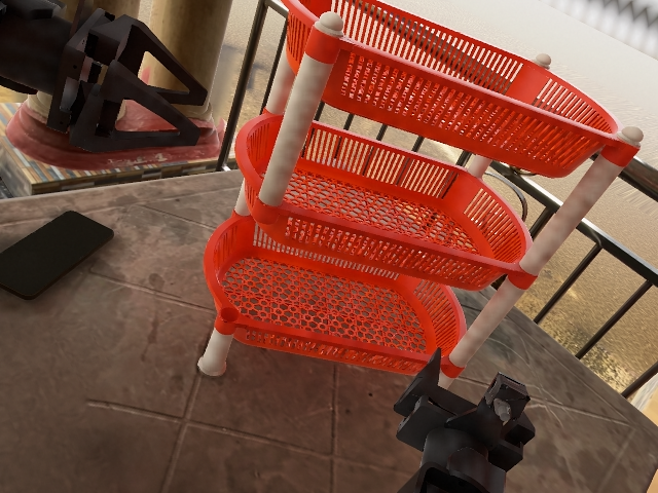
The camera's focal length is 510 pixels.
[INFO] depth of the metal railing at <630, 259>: 1.051 metres.
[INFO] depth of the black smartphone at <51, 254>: 0.645 metres.
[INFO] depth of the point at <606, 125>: 0.513 metres.
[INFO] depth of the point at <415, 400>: 0.495 metres.
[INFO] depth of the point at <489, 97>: 0.411 metres.
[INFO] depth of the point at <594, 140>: 0.442 metres.
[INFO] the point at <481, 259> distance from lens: 0.524 metres.
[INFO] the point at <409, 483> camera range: 0.432 metres.
